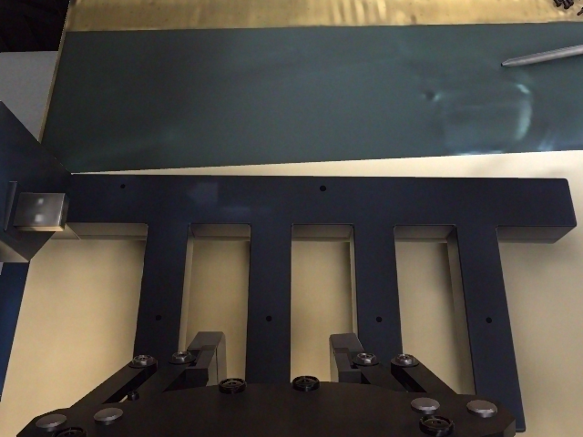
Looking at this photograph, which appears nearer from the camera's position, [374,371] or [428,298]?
[374,371]

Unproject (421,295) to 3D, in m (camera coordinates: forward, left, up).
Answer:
(0.230, -0.053, -0.032)

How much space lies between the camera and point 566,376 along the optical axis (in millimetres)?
215

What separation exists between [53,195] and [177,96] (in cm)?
11.3

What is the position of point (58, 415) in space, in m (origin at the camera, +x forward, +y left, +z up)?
(0.105, 0.044, -0.037)

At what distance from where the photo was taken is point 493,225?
222 mm

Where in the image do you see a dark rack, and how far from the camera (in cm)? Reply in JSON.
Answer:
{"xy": [522, 209], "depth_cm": 22.5}

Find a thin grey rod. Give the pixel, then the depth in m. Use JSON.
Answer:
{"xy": [517, 61], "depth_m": 0.288}

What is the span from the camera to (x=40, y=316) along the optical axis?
0.737 ft

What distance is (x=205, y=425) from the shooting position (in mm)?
102

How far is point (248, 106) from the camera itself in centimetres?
27.8

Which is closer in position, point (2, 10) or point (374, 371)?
point (374, 371)

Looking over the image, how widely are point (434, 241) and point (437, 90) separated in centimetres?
8.8

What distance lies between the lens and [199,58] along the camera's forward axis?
0.961ft

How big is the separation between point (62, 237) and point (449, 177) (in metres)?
0.164

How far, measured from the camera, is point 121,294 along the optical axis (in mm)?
229

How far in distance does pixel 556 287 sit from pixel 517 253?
0.020m

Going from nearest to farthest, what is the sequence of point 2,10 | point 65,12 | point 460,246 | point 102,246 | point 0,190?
point 0,190, point 460,246, point 102,246, point 65,12, point 2,10

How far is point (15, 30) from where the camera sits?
1.051m
